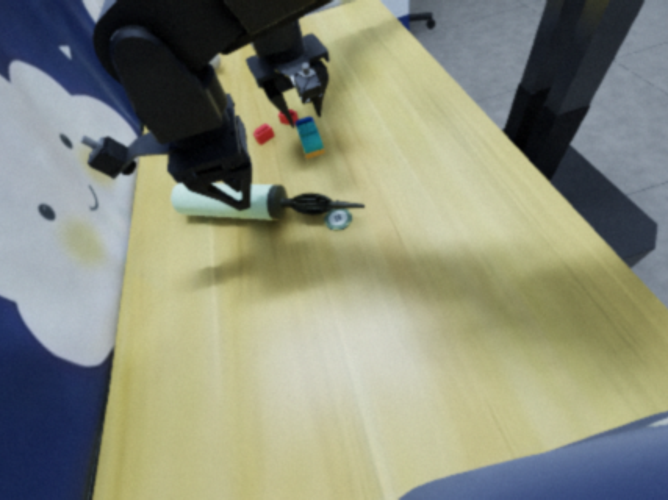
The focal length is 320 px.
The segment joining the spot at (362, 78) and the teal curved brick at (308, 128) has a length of 20.6 cm.
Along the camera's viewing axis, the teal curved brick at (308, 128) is 52.2 cm out.
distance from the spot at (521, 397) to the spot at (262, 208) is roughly 36.6 cm
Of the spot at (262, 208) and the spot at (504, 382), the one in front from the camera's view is the spot at (504, 382).
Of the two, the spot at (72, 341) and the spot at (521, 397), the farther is the spot at (72, 341).
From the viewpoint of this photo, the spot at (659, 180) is 122.9 cm away.
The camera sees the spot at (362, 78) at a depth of 63.4 cm.
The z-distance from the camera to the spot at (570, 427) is 28.0 cm.
